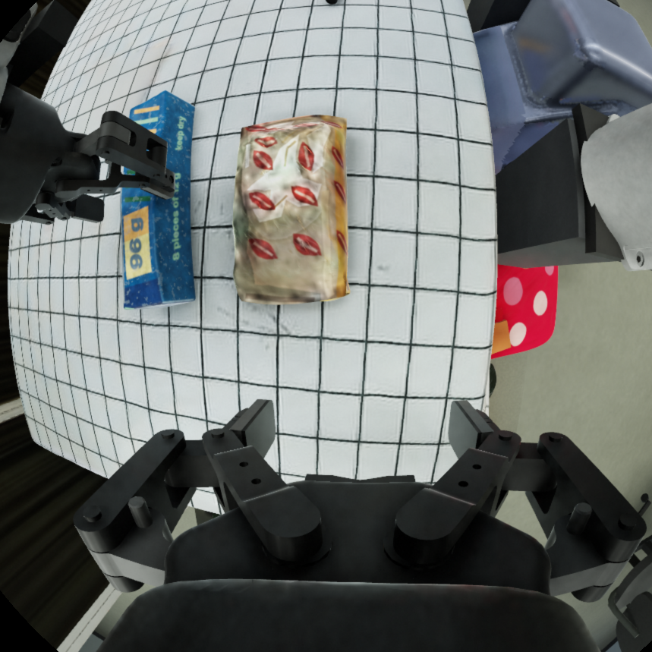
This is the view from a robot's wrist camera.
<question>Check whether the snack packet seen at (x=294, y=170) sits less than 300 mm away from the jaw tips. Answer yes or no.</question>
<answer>yes</answer>
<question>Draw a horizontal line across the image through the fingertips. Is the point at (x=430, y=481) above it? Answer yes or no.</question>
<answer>no</answer>
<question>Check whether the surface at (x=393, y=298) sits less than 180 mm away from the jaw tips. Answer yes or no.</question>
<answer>yes</answer>
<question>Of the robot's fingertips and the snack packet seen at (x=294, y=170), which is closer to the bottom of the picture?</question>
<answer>the robot's fingertips</answer>
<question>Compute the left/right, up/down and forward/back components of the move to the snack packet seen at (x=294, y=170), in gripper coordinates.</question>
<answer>left 50 mm, then up 148 mm, then forward 70 mm</answer>
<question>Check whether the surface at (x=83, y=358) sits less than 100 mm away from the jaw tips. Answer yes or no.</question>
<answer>no</answer>
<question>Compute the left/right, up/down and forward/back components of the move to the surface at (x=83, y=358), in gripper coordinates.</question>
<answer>left 339 mm, then down 16 mm, then forward 113 mm</answer>
